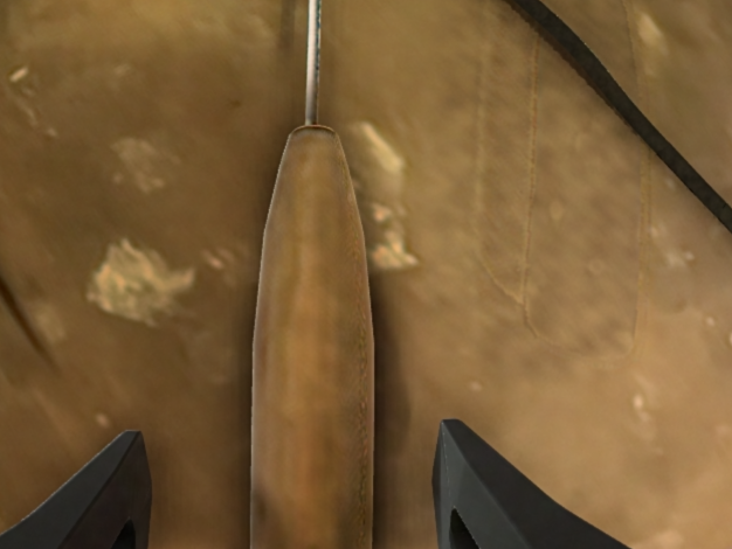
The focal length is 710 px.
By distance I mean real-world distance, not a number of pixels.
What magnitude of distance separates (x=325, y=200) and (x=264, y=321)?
0.073 ft

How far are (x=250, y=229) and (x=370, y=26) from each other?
0.161 ft

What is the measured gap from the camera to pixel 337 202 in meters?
0.116

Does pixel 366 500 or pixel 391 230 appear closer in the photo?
pixel 366 500

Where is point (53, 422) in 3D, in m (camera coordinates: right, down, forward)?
(-0.059, 0.028, 0.123)

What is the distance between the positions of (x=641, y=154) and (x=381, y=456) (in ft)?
0.269

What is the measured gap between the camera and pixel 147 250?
129 mm

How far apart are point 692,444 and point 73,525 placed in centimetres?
11.8

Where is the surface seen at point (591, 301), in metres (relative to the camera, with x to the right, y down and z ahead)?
(0.045, 0.005, 0.136)

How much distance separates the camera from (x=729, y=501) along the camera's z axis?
0.435 ft

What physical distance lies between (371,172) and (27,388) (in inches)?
3.08

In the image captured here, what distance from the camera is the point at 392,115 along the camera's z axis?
0.137 m

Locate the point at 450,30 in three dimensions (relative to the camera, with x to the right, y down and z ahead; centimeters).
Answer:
(1.8, -5.1, 14.2)

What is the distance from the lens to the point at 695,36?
0.148 meters

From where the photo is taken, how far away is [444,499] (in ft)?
0.349

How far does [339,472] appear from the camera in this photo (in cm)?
10.7

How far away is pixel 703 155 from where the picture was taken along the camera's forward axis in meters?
0.143

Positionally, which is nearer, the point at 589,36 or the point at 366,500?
the point at 366,500

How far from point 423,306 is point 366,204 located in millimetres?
22

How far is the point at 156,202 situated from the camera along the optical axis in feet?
0.428
